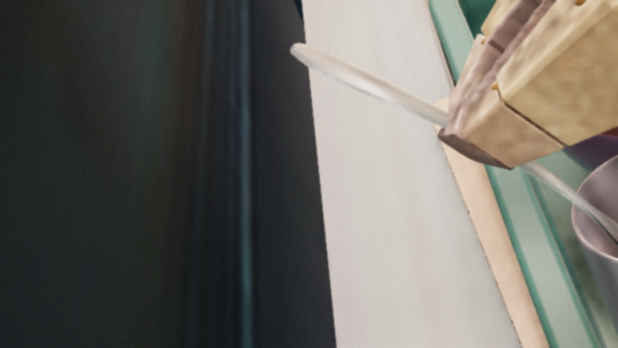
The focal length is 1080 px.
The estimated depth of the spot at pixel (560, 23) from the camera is 12.6 inches.
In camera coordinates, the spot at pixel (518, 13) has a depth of 13.7 inches.
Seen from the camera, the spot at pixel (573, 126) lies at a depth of 13.2 inches.
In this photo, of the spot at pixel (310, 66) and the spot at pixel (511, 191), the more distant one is the spot at pixel (511, 191).
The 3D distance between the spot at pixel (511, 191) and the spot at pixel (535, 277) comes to 2.1 inches.
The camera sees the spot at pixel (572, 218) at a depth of 15.7 inches.
